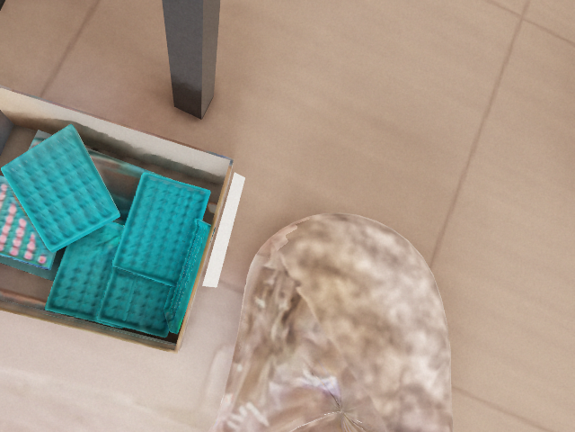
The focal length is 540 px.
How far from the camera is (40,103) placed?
1.983 ft

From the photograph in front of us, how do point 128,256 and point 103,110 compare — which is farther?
point 103,110

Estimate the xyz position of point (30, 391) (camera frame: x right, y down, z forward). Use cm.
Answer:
(-32.2, 22.0, 67.5)

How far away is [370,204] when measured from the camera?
79.3cm

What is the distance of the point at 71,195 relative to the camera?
2.046ft

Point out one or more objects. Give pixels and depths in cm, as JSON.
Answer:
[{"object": "teal tray", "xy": [44, 191], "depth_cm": 62.0}]

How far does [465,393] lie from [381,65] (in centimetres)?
50.3

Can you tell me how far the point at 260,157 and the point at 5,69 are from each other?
36.8 centimetres

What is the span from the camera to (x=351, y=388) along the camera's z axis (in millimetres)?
593

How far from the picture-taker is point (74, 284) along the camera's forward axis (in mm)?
637

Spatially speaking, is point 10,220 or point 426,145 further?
point 426,145

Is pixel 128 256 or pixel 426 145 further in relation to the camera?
pixel 426 145

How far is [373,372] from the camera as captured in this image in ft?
1.961

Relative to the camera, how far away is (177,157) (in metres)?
0.676

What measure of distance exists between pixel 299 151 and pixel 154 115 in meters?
0.214

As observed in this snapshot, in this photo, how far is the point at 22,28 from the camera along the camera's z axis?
29.66 inches

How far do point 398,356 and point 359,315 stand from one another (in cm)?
6.4

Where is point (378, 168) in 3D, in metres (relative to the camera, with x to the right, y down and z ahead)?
(0.136, -0.071, 0.805)
